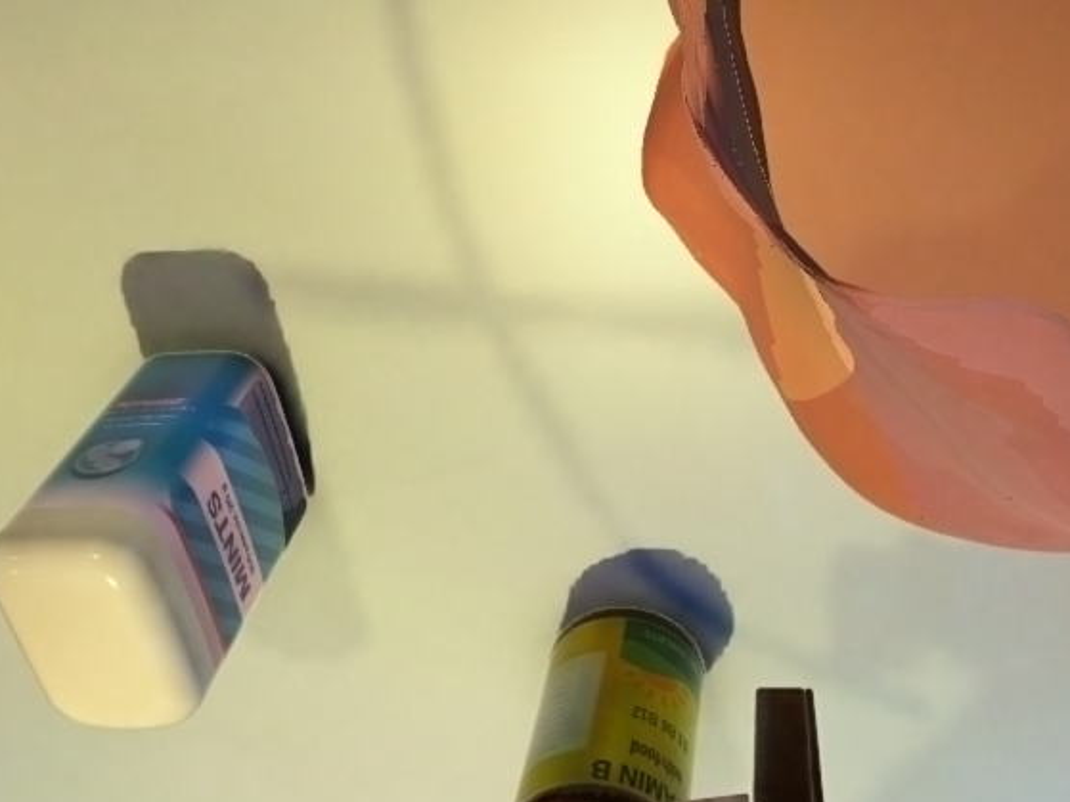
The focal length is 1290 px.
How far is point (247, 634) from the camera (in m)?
0.423
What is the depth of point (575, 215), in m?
0.326
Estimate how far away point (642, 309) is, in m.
0.341
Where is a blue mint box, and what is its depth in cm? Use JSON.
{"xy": [178, 571], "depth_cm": 30.3}
